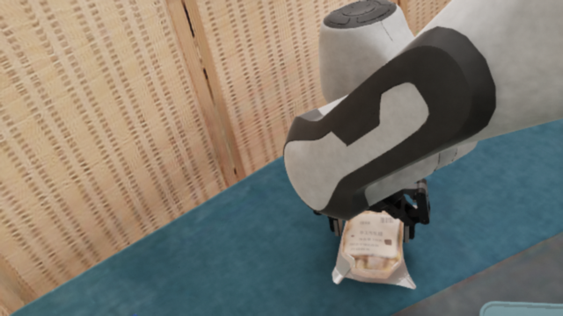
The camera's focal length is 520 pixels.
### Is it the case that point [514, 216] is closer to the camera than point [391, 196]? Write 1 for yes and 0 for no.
0

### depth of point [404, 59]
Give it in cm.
28.6

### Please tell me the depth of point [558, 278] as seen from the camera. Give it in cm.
65.9

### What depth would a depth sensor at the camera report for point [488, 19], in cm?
25.1

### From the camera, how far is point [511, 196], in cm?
76.7

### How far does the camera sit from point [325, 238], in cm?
76.5

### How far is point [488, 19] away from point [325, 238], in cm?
54.7

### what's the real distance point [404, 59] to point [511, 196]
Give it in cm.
56.3

